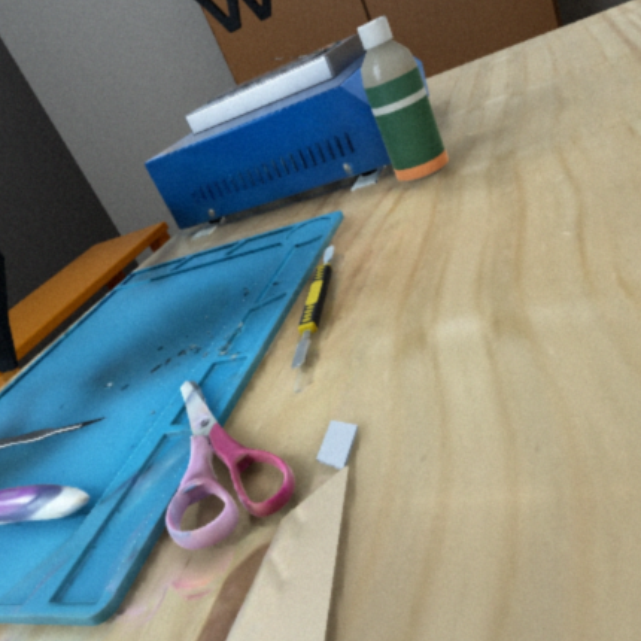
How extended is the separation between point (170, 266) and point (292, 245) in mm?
162

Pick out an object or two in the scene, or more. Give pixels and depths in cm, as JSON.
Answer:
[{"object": "small rectangular block", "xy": [346, 434], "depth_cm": 24.0}, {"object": "pink scissors", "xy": [204, 485], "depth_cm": 23.8}, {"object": "blue machine", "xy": [300, 137], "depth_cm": 53.9}]

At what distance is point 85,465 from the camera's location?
30.4cm

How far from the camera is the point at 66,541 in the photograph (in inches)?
10.08

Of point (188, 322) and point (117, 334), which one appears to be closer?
point (188, 322)

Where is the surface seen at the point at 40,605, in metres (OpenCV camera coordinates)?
(-0.106, 0.107, 0.224)

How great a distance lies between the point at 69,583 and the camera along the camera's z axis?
0.763ft

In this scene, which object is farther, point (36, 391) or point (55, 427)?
point (36, 391)

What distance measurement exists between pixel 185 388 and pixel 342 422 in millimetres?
107

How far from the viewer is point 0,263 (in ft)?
1.167

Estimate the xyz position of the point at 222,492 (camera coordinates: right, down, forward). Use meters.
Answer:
(-0.038, 0.066, 0.226)

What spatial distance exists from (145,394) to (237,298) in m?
0.102

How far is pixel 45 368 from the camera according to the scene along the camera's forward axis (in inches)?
17.99

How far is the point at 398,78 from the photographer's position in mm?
443

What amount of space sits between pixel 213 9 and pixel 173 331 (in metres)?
0.374

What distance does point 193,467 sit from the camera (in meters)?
0.249

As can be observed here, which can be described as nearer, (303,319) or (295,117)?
(303,319)

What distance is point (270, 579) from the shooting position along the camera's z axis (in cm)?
19.4
